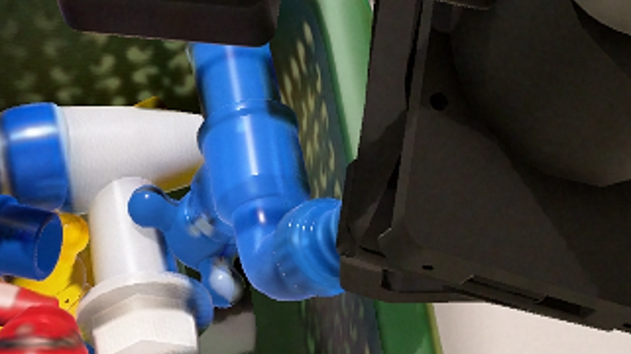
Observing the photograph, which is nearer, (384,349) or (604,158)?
(604,158)

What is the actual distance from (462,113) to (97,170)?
0.19 meters

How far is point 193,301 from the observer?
2.064 feet

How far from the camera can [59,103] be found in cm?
69.7

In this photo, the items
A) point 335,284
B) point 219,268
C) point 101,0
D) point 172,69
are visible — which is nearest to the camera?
point 101,0

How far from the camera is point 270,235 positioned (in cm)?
60.2

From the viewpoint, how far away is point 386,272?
56.1 cm

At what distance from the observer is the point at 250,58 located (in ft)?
2.08

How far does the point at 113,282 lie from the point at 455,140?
0.17 metres

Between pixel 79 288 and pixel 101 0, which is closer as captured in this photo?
pixel 101 0

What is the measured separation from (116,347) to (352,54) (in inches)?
3.81

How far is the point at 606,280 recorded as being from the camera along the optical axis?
0.48m

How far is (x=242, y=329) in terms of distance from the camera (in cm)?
68.9

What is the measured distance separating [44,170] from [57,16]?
0.05 m

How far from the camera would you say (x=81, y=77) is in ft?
2.26

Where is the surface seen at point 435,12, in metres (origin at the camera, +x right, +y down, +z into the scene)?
(0.024, -0.033, 0.485)

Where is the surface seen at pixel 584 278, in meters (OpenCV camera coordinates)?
(0.053, 0.020, 0.478)
